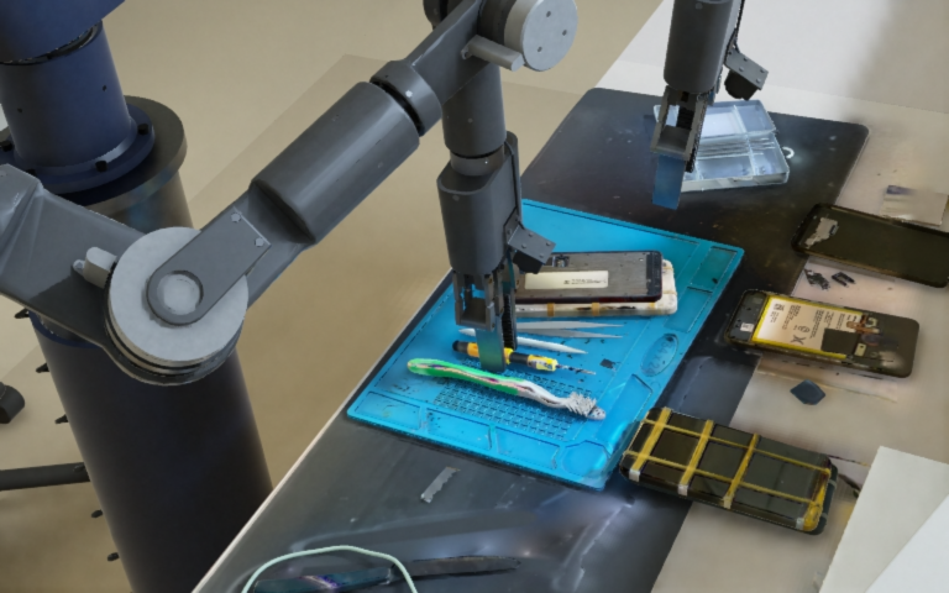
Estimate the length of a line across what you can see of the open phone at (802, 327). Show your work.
Real size ≈ 15.7 cm
Edge pixels: (732, 314), (915, 350)
Size in pixels = √((915 - 732)² + (350 - 314)²) = 187 px
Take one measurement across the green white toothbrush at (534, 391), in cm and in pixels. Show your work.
Real size ≈ 17.7 cm
Edge pixels: (411, 360), (604, 410)
Size in pixels = √((604 - 411)² + (410 - 360)²) = 199 px
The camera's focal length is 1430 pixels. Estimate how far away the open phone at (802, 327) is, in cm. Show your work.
Depth = focal length · real size / size in pixels = 1430 · 15.7 / 187 = 120.1 cm
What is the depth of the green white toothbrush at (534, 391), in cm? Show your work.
Depth = focal length · real size / size in pixels = 1430 · 17.7 / 199 = 127.2 cm
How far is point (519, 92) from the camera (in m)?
3.078
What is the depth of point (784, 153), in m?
1.462
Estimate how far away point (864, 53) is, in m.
1.604
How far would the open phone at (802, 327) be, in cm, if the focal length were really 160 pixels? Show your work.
Depth = focal length · real size / size in pixels = 160 · 15.7 / 187 = 13.4 cm
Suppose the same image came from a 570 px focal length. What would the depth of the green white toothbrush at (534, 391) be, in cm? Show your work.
Depth = focal length · real size / size in pixels = 570 · 17.7 / 199 = 50.7 cm
